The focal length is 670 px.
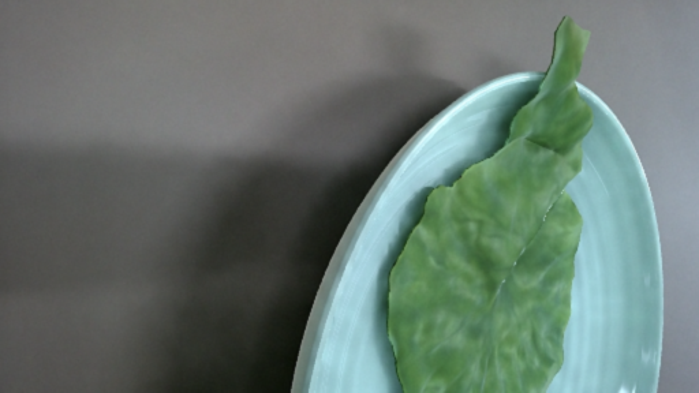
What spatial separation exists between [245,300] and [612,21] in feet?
0.742

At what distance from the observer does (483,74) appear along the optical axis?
0.238 m

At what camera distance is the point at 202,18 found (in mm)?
158

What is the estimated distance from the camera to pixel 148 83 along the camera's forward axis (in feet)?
0.489

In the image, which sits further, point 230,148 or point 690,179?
point 690,179

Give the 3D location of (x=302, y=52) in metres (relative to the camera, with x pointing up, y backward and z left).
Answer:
(0.039, -0.179, 0.013)

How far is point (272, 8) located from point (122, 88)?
4.7 centimetres

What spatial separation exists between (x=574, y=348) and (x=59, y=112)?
0.720 ft

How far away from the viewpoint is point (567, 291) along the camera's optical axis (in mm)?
263

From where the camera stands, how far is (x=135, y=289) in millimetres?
150

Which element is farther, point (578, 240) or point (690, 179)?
point (690, 179)

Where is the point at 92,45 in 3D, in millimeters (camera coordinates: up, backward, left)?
(32, -140, 54)

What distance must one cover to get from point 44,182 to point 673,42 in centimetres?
33.3

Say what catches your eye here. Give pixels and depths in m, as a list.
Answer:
- green lettuce [512, 291]: 0.234 m

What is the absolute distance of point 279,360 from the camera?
0.179 m

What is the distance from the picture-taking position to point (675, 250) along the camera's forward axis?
0.373m

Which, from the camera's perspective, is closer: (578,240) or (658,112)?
(578,240)

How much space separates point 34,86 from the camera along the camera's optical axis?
0.434ft
